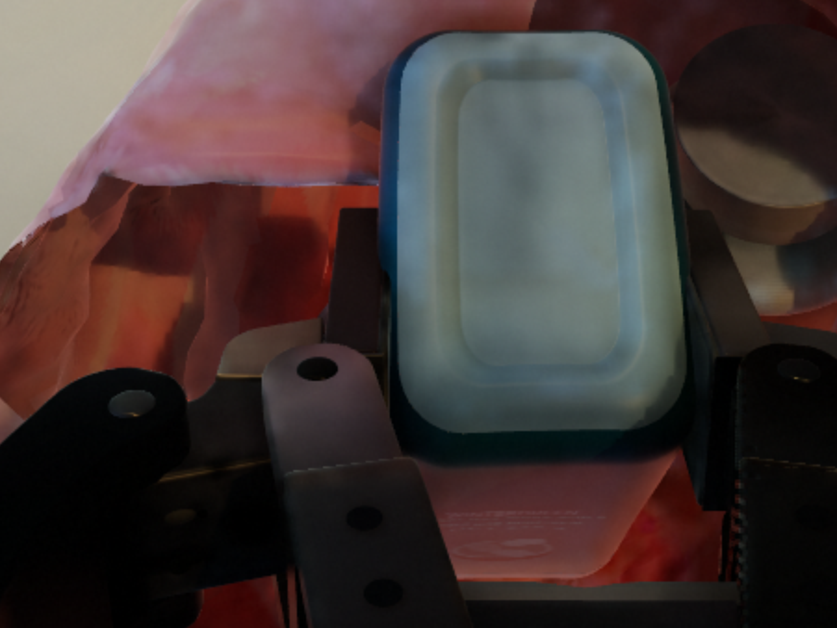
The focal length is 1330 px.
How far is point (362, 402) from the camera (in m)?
0.13
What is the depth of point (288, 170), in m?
0.19
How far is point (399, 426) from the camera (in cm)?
15.4
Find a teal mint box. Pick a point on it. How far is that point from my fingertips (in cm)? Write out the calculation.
Where the fingertips would meet: pixel (525, 272), depth: about 18.5 cm
Teal mint box: pixel (529, 352), depth: about 15.6 cm
Forward = object depth - fingertip depth = 15.6 - 18.5 = -2.9 cm
Right of the fingertips: about -0.2 cm
Down from the fingertips: about 0.7 cm
Total distance = sqrt(forward^2 + right^2 + down^2) = sqrt((-2.9)^2 + (-0.2)^2 + 0.7^2) = 3.0 cm
